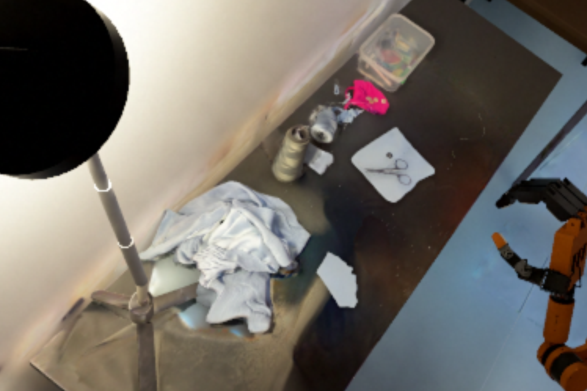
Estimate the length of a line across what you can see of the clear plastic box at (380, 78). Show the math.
True size ≈ 9.9 cm
Opposite edges: (356, 63), (396, 88)
Size in pixels = sqrt((396 - 356)^2 + (88 - 63)^2) = 47 px
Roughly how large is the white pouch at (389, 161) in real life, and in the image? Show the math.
True size ≈ 12.0 cm
Opposite edges: (372, 142), (412, 187)
Size in pixels = sqrt((412 - 372)^2 + (187 - 142)^2) = 60 px
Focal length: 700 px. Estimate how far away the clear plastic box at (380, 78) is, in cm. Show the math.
Depth = focal length * true size / size in pixels = 700 * 9.9 / 47 = 147.4 cm
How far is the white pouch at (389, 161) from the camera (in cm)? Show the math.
Depth = focal length * true size / size in pixels = 700 * 12.0 / 60 = 140.0 cm
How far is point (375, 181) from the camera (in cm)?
132.7
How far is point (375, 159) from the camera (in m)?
1.351
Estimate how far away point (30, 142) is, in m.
0.428
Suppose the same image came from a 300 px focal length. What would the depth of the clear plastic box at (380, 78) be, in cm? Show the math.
Depth = focal length * true size / size in pixels = 300 * 9.9 / 47 = 63.2 cm
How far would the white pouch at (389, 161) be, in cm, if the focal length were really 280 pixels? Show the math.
Depth = focal length * true size / size in pixels = 280 * 12.0 / 60 = 56.0 cm
